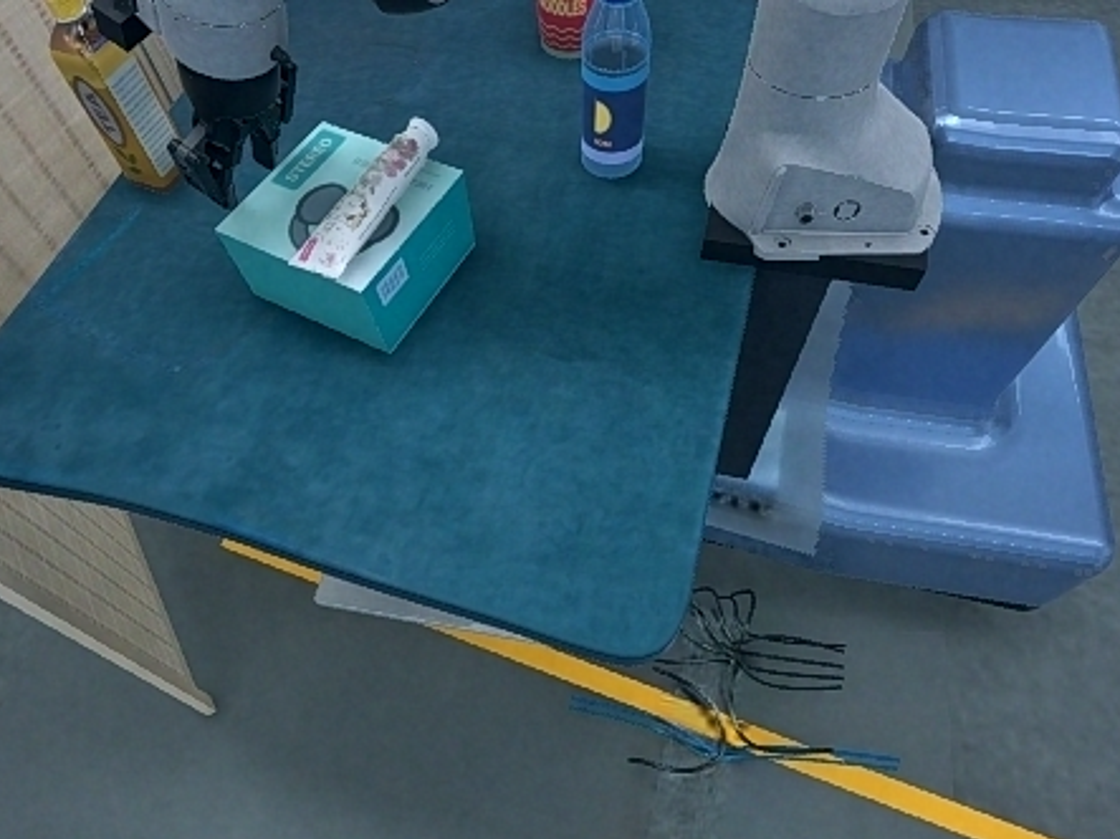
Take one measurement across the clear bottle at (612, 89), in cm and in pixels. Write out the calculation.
Physical size ~ 6.2 cm
Edge pixels: (581, 89), (646, 89)
Size in the image = 646 - 581 = 65 px
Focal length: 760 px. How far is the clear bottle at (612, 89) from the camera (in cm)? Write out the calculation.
Depth = focal length * physical size / size in the image = 760 * 6.2 / 65 = 72.5 cm
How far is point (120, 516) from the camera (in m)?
1.404
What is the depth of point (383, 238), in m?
0.666
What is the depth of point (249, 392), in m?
0.708
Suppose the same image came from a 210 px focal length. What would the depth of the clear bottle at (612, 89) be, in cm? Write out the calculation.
Depth = focal length * physical size / size in the image = 210 * 6.2 / 65 = 20.0 cm
